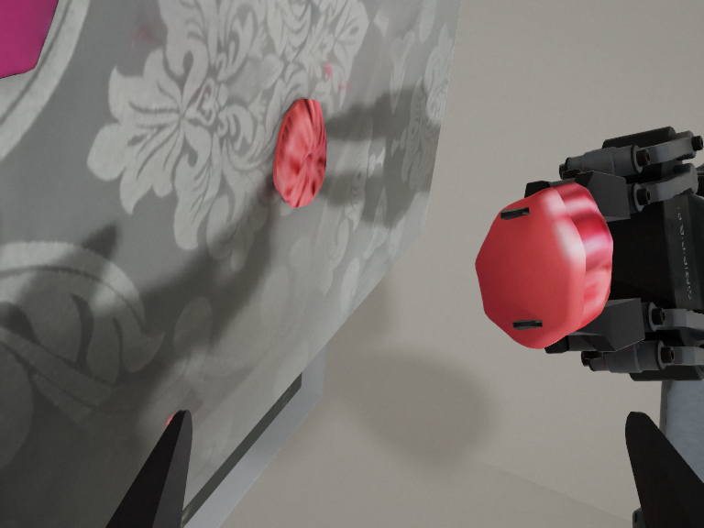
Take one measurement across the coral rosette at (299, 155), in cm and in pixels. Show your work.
Actual span ≈ 5.0 cm
Edges: (297, 206), (303, 99)
Span in the image = sqrt((303 - 297)^2 + (206 - 99)^2) = 107 px
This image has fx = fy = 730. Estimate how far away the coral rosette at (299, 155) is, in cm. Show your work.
Depth = focal length * actual span / span in the image = 730 * 5.0 / 107 = 34.1 cm
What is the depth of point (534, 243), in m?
0.18
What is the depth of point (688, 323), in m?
0.23
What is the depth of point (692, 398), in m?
0.46
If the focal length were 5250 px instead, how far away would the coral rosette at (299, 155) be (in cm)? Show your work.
Depth = focal length * actual span / span in the image = 5250 * 5.0 / 107 = 245.3 cm
